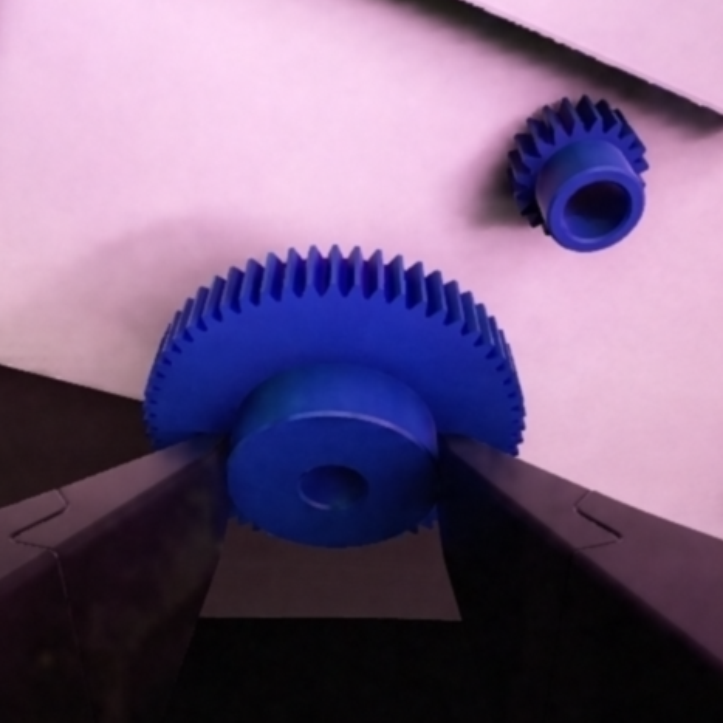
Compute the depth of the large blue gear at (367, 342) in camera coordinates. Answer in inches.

3.9 in

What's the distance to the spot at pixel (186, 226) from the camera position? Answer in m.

0.135 m

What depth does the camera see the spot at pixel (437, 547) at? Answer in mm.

222 mm

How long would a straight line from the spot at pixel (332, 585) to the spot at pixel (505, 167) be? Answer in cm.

16.4 cm

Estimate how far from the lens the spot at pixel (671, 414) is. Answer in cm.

17.0 cm

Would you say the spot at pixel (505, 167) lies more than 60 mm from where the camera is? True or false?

True

